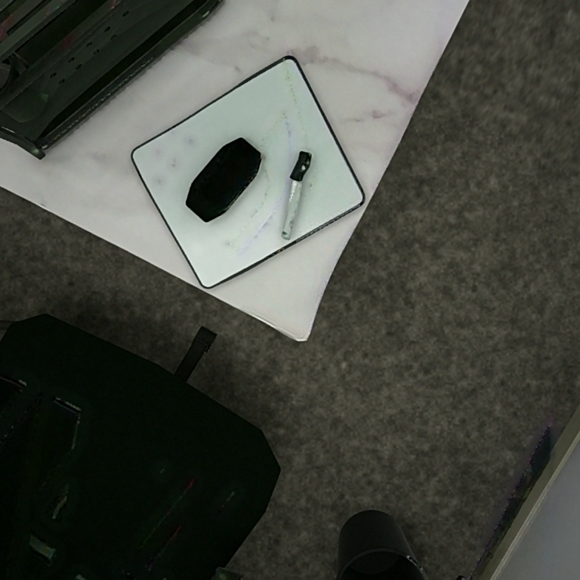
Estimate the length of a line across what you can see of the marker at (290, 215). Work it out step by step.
Actual size ≈ 7.9 cm
Opposite edges: (286, 240), (297, 181)
Apparent size = √((297 − 286)² + (240 − 181)²) = 60 px
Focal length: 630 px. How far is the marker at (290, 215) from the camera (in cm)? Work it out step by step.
Depth = focal length × actual size / apparent size = 630 × 7.9 / 60 = 83.0 cm
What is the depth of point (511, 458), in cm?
160.5
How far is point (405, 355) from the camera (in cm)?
158.7
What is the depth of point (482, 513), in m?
1.615
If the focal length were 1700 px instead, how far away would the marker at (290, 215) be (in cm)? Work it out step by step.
Depth = focal length × actual size / apparent size = 1700 × 7.9 / 60 = 223.8 cm
